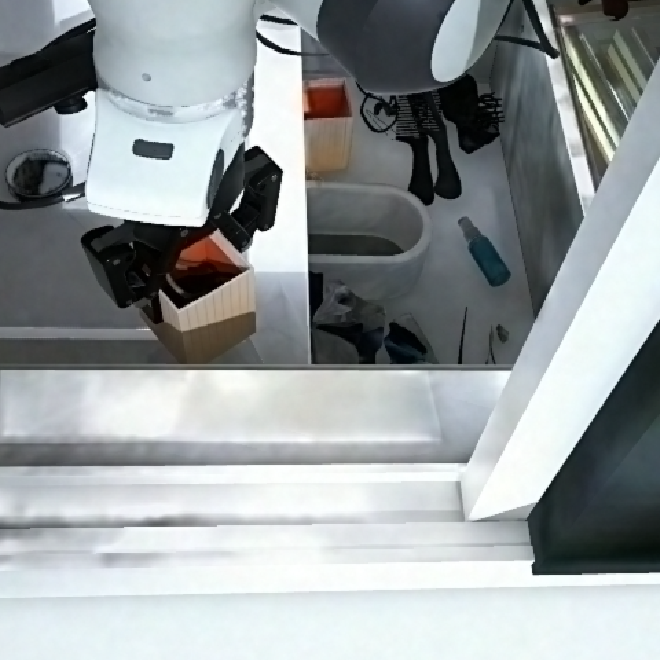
How much distance separates the camera from the wide black comb at pixel (424,175) in cm? Answer in JSON.
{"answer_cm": 121.9}
Give me the depth of the point at (517,98). Use cm. Answer in JSON.
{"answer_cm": 120.4}
Which is farther from the spot the photo was taken from, the point at (528,248) or the point at (635,310)? Answer in JSON.
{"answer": "point at (528,248)"}
